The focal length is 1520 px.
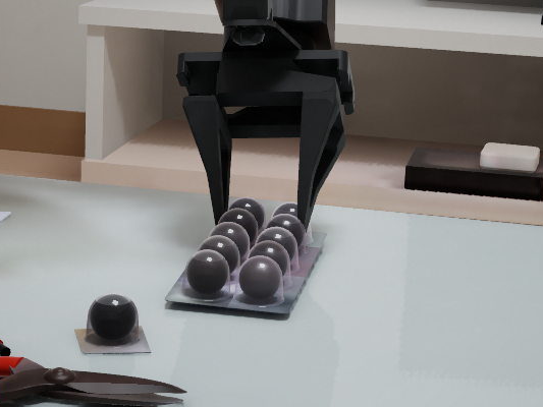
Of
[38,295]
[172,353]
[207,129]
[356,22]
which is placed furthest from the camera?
[356,22]

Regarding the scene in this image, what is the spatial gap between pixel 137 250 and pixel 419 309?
18.1cm

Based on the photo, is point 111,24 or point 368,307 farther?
point 111,24

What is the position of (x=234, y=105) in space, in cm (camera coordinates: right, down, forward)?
(-2.2, -5.8, 90.2)

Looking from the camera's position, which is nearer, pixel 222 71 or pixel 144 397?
pixel 144 397

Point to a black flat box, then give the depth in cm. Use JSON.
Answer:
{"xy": [418, 175], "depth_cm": 245.5}

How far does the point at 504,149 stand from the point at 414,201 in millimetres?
174

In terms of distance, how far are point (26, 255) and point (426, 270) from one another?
231mm

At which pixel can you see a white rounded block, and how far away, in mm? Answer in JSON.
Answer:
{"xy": [520, 164], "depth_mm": 2439}

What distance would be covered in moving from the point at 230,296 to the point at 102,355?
10.4 centimetres

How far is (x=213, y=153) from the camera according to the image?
0.89 metres

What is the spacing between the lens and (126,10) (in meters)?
2.49

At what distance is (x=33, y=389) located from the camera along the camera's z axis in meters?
0.65

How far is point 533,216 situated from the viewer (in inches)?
95.77

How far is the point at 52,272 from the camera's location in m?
0.84

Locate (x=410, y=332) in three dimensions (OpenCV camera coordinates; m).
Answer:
(0.070, 0.065, 0.773)

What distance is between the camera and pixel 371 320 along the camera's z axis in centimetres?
78.9

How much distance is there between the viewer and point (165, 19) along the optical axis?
8.132ft

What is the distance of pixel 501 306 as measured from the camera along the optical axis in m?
0.82
